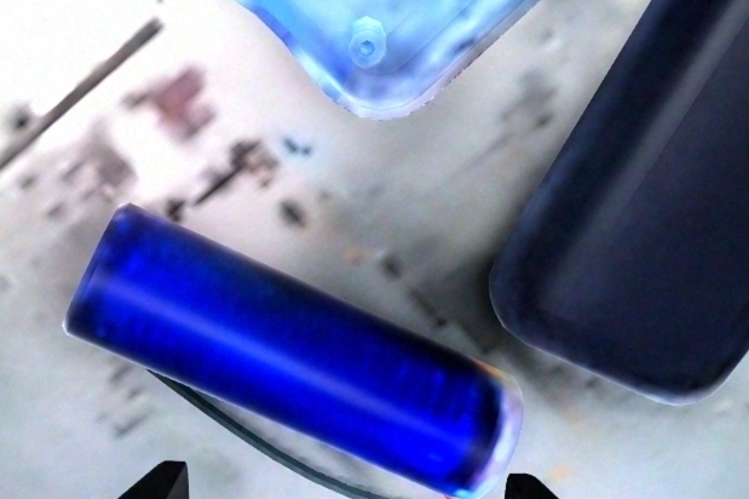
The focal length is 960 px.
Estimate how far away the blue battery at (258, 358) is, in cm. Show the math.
Actual size ~ 6.9 cm
Opposite edges: (81, 278), (504, 470)
Size in pixels = sqrt((504 - 81)**2 + (470 - 278)**2) = 465 px
Depth = focal length * actual size / size in pixels = 960 * 6.9 / 465 = 14.2 cm
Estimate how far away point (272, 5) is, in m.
0.14
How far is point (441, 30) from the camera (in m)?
0.14
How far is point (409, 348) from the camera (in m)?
0.15
